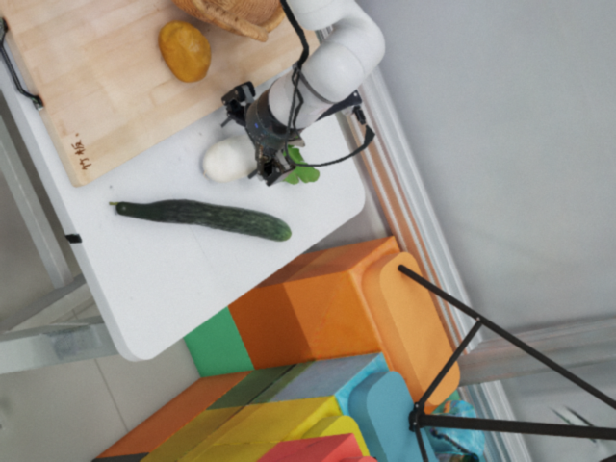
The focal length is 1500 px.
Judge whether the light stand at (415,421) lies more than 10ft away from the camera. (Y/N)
N

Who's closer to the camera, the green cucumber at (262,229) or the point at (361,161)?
the green cucumber at (262,229)

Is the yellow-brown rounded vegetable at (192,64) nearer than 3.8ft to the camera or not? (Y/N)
N

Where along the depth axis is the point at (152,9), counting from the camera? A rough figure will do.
approximately 7ft

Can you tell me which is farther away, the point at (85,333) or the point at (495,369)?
the point at (495,369)

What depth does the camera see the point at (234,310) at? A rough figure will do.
approximately 9ft

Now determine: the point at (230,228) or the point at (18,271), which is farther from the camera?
the point at (18,271)

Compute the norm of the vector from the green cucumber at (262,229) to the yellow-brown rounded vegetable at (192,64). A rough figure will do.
approximately 1ft

